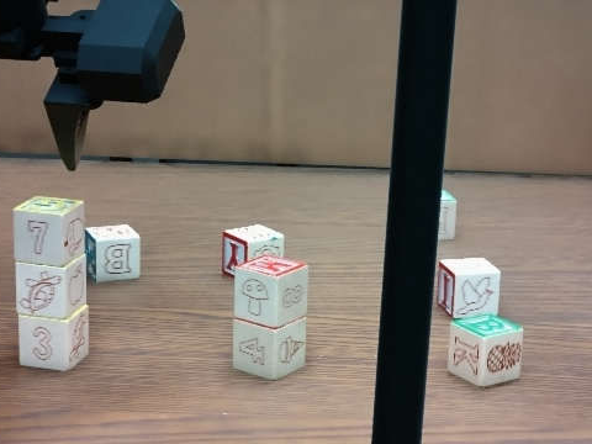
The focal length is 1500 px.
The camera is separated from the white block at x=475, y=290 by 0.93m.
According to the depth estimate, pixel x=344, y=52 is 1.27m from the camera.
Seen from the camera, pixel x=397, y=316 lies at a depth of 0.50m.
